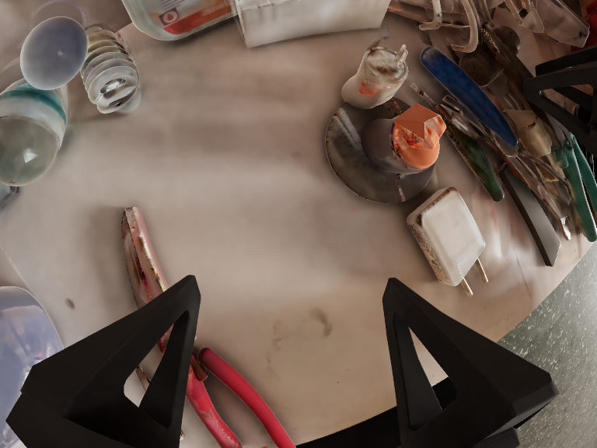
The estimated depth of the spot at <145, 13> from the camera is 13.5 centimeters.
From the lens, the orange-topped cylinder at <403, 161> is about 14.4 centimeters away.
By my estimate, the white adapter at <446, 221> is 16.5 centimeters from the camera.
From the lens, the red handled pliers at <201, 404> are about 15.9 centimeters away.
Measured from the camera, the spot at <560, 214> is 18.1 centimeters away.
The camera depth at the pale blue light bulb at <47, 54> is 9.9 centimeters.
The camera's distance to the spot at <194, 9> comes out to 15.6 centimeters.
